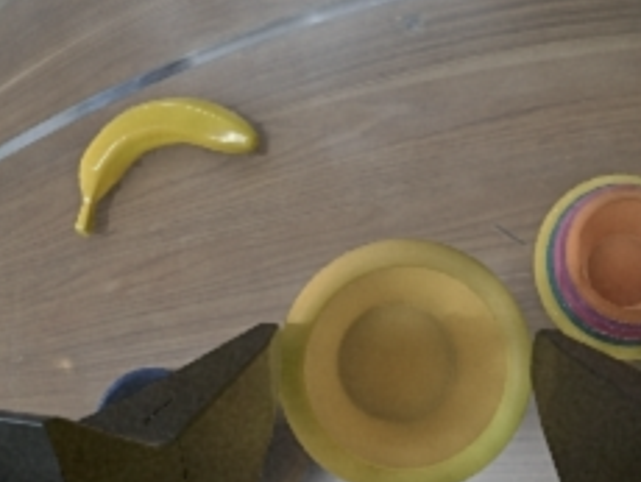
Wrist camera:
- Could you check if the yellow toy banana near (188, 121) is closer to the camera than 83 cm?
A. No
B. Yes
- B. Yes
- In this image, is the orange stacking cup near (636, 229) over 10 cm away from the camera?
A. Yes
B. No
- A. Yes
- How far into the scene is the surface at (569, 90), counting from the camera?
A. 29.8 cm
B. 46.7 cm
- A. 29.8 cm
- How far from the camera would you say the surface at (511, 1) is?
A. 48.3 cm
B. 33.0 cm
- B. 33.0 cm
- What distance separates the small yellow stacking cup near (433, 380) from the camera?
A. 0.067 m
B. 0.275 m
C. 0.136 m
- C. 0.136 m
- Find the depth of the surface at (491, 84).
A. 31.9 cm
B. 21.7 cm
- A. 31.9 cm
